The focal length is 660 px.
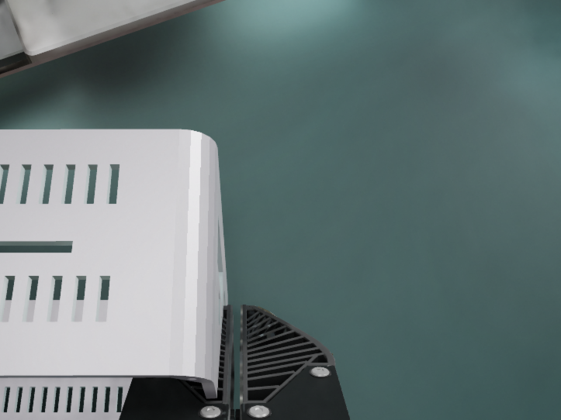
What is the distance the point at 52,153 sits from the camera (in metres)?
0.147

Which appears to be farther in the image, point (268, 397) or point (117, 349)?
point (268, 397)

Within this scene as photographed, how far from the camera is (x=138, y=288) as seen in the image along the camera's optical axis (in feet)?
0.444

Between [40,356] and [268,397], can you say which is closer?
[40,356]

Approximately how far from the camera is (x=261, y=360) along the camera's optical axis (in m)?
0.171

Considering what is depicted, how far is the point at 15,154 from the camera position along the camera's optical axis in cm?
14.7

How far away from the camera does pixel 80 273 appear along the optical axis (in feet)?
0.446

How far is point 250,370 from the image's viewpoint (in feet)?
0.547

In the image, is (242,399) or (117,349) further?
(242,399)

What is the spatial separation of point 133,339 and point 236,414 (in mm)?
36

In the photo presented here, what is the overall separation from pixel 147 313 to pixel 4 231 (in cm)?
3.7

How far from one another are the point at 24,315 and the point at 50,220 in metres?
0.021

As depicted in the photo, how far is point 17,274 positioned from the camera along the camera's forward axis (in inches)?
5.32

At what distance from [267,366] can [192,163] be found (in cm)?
5.7

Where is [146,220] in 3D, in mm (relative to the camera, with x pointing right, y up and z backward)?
(-29, -2, -142)

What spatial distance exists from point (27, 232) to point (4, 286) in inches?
0.49

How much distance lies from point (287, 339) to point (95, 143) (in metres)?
0.076

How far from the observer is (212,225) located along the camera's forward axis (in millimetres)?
148

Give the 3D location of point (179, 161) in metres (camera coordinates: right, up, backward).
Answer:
(-0.023, 0.011, -0.148)

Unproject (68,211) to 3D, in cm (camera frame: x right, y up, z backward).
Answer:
(-4.6, 0.0, -14.2)

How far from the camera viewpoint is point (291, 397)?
0.501ft
